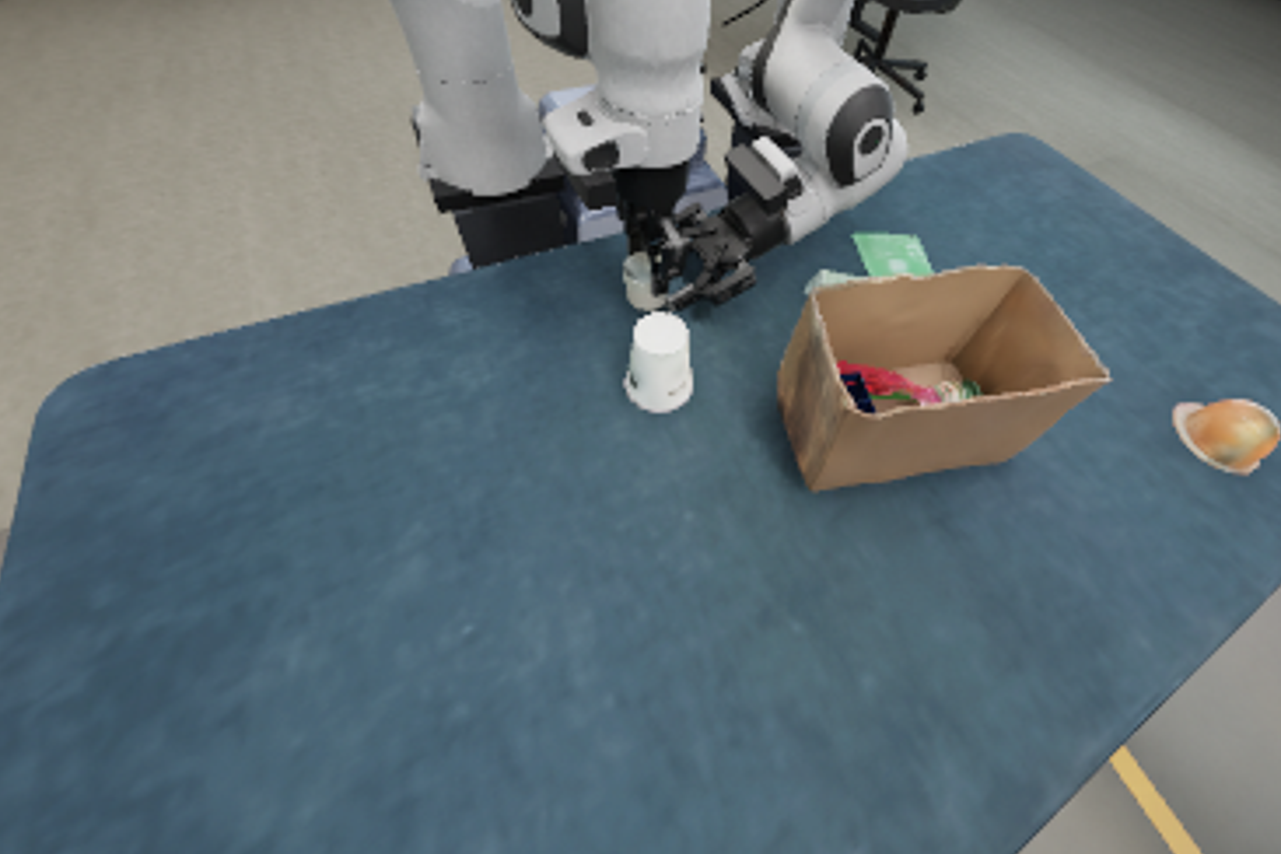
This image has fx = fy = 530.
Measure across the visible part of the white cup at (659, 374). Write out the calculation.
Real span ~ 10.6 cm
Edges: (659, 311), (659, 413)
Span in pixels = 413 - 311 = 102 px
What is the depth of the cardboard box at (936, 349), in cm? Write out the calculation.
Real span ~ 19.4 cm
Edges: (924, 276), (956, 468)
Span in pixels = sqrt((956 - 924)**2 + (468 - 276)**2) = 195 px
Distance = focal length * real span / span in pixels = 530 * 19.4 / 195 = 52.7 cm
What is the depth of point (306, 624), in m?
0.407
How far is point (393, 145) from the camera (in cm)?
199.0
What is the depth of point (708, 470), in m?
0.519
